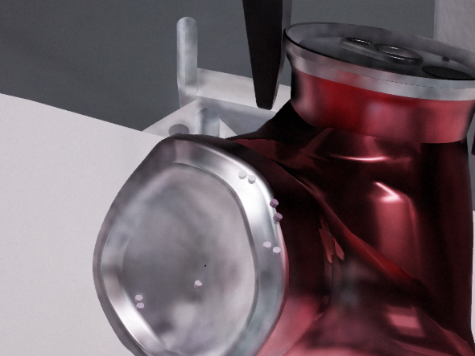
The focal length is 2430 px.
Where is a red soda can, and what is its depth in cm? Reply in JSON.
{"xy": [282, 268], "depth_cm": 55.5}
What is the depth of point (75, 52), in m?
2.013
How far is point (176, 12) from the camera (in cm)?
204.3
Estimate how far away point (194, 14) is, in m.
2.041
